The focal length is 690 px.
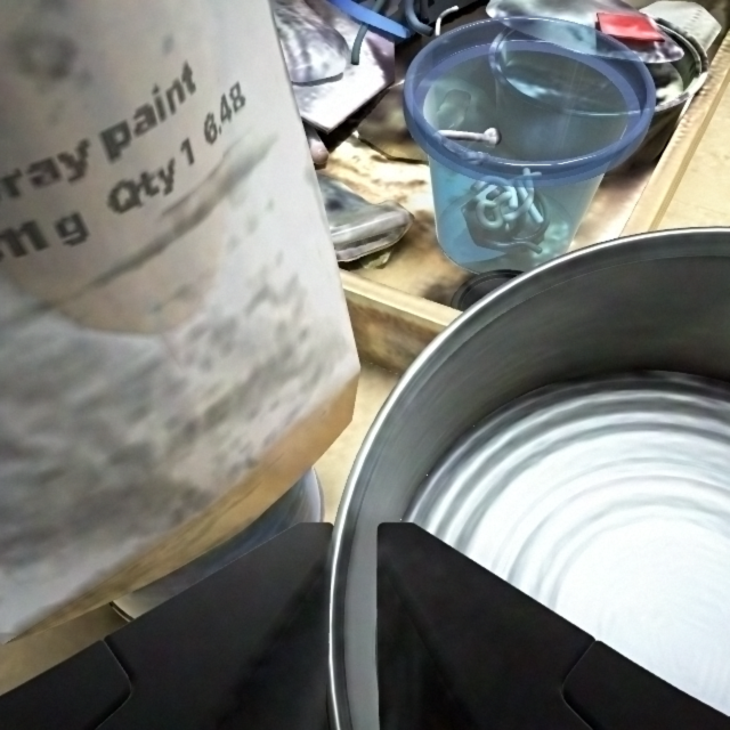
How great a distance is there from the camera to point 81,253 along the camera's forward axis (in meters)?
0.082

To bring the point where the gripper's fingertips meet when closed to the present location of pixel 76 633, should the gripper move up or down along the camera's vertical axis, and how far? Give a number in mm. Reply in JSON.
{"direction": "down", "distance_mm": 49}

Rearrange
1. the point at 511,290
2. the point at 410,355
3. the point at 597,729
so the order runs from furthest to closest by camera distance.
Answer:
1. the point at 410,355
2. the point at 511,290
3. the point at 597,729

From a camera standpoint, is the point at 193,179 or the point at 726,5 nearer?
the point at 193,179

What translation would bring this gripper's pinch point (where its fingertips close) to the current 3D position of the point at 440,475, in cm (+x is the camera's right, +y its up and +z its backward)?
(1.3, 0.7, -2.7)

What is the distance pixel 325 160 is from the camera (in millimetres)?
292

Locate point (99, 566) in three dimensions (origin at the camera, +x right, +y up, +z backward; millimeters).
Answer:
(-44, -34, -115)

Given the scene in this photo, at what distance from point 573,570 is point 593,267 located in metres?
0.042

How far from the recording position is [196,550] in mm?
139

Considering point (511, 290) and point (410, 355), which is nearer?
point (511, 290)

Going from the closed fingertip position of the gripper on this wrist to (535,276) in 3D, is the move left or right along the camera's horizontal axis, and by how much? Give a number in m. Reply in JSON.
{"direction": "right", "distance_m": 0.022}

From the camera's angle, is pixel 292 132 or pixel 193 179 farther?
pixel 292 132

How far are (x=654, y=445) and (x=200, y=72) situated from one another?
0.268ft

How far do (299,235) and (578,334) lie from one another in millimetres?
49

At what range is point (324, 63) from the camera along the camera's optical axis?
0.300m

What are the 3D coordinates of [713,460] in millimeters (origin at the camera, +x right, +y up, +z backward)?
(51, -14, -102)

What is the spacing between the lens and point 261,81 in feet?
0.326

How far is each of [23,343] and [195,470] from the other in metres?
0.040

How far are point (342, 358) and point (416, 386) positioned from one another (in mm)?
64

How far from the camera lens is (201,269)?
0.321 feet

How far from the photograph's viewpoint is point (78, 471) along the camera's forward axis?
101 millimetres

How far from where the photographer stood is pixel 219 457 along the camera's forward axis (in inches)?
4.70

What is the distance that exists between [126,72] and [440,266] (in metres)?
0.188

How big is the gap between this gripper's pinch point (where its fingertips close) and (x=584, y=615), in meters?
0.037

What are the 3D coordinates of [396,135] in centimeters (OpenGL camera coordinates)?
(1.4, 10.0, -30.0)

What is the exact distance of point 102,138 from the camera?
0.075 meters

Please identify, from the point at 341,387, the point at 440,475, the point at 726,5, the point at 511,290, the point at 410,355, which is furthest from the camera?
the point at 726,5
